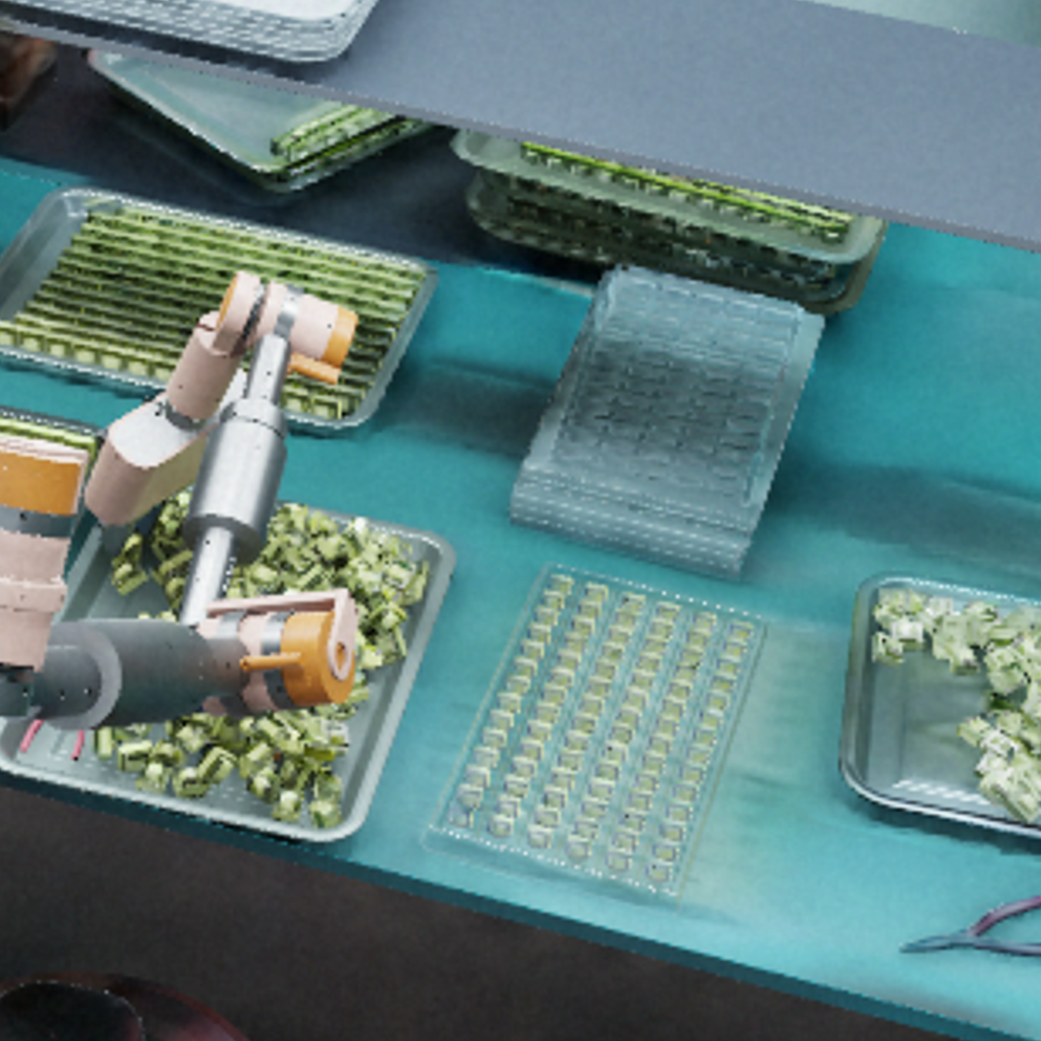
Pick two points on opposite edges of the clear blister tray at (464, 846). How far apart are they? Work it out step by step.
True span ~ 20.0 cm
Edge pixels: (483, 696), (726, 775)
Apparent span = sqrt((726 - 483)**2 + (775 - 696)**2) = 256 px
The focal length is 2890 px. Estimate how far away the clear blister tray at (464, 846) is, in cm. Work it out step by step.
Distance = focal length * true span / apparent span = 2890 * 20.0 / 256 = 225.8 cm
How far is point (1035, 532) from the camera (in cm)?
253.7
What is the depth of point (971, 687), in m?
2.359
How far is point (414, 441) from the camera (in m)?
2.571
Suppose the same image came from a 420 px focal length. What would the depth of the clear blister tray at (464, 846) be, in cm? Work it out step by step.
Distance = focal length * true span / apparent span = 420 * 20.0 / 256 = 32.8 cm
